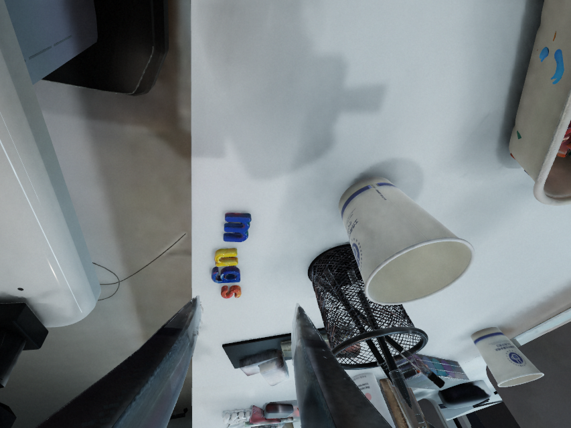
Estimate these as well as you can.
Q: depth of the point at 132,393
A: That's 57 mm.
Q: depth of the point at 226,222
A: That's 229 mm.
Q: depth of the black mesh pen container seen at 337,253
A: That's 274 mm.
Q: depth of the black rounded case seen at 472,390
A: That's 843 mm.
Q: depth of the point at 82,308
A: That's 282 mm.
Q: depth of the white paper cup seen at 418,258
A: That's 216 mm.
Q: In this picture, how far from the camera is the point at 341,180?
A: 221 mm or so.
Q: Camera-to-point at 251,227 range?
A: Its depth is about 238 mm.
